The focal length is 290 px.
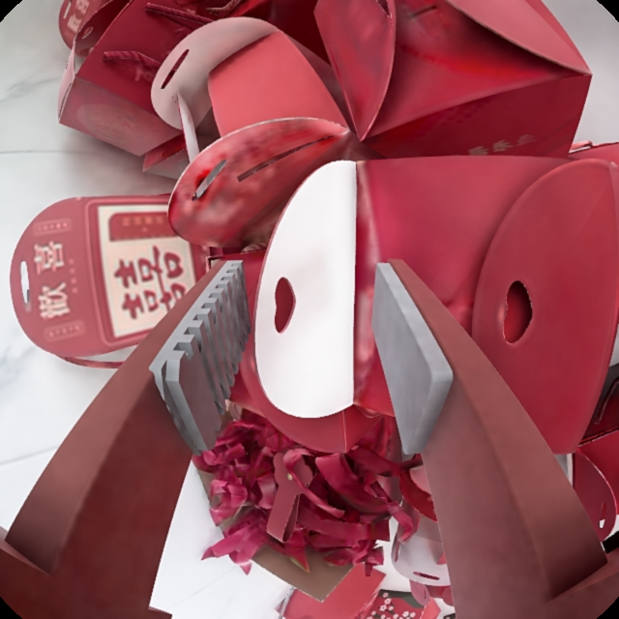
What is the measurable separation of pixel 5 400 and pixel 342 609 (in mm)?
523

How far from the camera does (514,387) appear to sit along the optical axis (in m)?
0.066

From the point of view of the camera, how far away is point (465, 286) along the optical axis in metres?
0.075

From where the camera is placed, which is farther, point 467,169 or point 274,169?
point 274,169

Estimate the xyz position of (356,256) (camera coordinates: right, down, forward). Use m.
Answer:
(0.016, -0.018, 0.095)

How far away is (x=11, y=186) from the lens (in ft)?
0.430

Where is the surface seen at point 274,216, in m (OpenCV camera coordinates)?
(-0.017, -0.046, 0.137)

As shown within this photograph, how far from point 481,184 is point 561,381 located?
2.37 inches

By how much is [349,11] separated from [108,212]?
6.24 inches

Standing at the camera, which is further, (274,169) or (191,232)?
(191,232)

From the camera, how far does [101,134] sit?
0.163m

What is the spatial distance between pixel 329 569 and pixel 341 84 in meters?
0.368

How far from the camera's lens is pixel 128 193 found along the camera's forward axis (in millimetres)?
222

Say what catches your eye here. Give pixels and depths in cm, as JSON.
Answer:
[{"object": "red strap", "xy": [286, 489], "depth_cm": 19.7}]

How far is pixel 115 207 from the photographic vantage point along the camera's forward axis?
138 mm

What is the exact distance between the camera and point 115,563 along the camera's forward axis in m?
0.017

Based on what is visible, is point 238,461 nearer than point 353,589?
Yes

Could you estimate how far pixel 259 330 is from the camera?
65 mm
